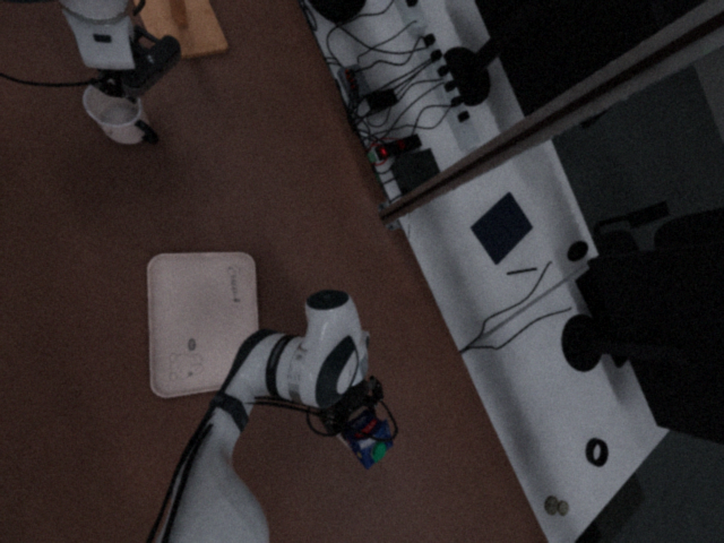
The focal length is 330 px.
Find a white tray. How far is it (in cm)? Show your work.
Pixel: (204, 300)
Edges: (201, 252), (205, 391)
Size in pixels = sqrt((205 - 201)^2 + (391 - 252)^2) = 139 px
True size: about 31.0 cm
Distance from the camera = focal length * true size / size in pixels = 330 * 31.0 / 139 = 73.6 cm
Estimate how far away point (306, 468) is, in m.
0.803
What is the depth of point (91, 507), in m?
0.654
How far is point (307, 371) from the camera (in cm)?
46.3
